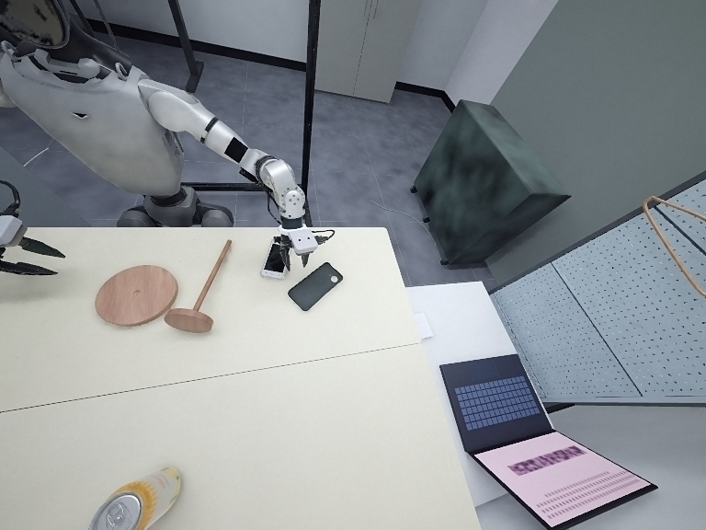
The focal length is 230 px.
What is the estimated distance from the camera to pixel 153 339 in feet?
1.601

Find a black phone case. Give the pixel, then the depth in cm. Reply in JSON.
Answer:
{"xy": [324, 283], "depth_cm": 64.1}

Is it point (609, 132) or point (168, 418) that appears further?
point (609, 132)

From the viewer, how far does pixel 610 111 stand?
117.9 centimetres

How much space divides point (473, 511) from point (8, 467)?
81.9 centimetres

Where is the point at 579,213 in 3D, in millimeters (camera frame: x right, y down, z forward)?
(1318, -302, 1323)

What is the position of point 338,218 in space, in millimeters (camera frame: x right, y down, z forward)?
(-115, -374, 1830)

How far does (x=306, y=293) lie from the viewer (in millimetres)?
614

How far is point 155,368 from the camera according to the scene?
0.464m

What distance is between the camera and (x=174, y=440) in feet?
1.371

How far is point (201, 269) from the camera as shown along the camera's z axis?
1.927 feet

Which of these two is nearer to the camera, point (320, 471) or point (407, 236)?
point (320, 471)

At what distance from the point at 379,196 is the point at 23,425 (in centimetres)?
207.3

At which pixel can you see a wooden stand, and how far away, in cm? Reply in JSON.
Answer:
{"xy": [195, 324], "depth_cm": 47.6}

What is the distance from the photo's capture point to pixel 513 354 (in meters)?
0.820

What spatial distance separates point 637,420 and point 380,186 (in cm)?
206.5

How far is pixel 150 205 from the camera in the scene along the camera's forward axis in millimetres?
695

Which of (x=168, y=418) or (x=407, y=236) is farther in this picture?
(x=407, y=236)

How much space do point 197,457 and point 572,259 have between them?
1071 millimetres
